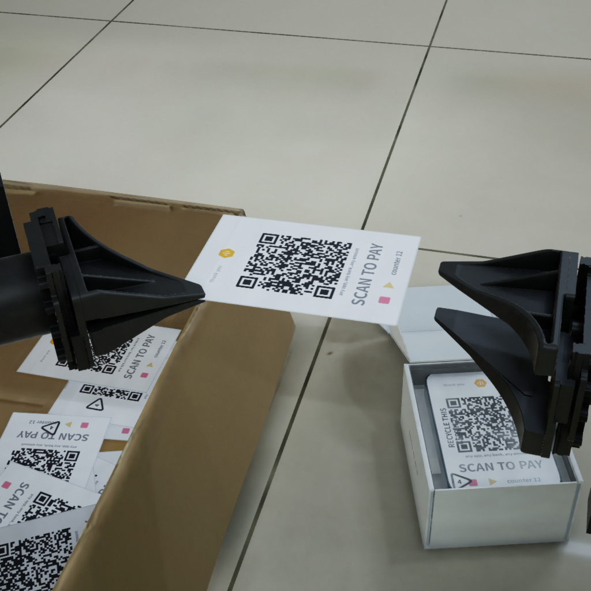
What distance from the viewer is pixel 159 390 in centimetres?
73.4

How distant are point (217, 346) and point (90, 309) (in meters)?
0.248

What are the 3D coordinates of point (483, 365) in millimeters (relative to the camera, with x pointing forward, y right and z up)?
(596, 121, -45)

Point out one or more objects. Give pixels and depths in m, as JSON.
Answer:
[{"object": "qr card", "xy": [370, 286], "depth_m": 0.619}]

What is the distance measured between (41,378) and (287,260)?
443 mm

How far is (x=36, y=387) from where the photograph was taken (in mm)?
974

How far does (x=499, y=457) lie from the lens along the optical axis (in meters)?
0.801

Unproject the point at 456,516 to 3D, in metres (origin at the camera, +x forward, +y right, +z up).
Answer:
(0.786, 0.136, -0.187)

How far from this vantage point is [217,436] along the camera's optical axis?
801 mm

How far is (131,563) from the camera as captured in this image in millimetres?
657

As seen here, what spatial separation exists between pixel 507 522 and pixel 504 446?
0.065 metres

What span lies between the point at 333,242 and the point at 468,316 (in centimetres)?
11.0

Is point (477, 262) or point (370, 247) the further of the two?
point (370, 247)

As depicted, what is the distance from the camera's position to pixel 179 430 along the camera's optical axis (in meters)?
0.747

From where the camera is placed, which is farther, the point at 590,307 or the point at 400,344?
the point at 400,344

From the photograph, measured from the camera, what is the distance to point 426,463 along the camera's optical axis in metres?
0.783

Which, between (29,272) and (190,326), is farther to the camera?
(190,326)

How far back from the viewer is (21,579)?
78.4 cm
